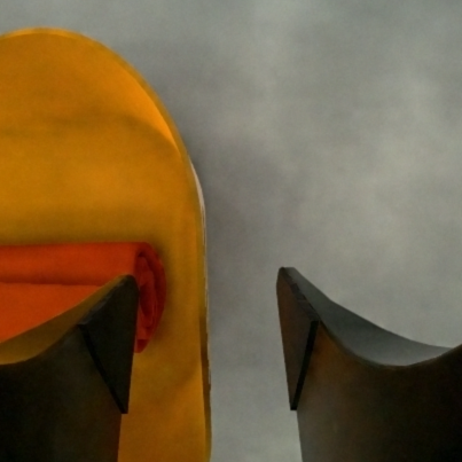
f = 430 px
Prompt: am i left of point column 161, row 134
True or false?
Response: false

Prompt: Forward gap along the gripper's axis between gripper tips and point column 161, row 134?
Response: roughly 4.0 inches

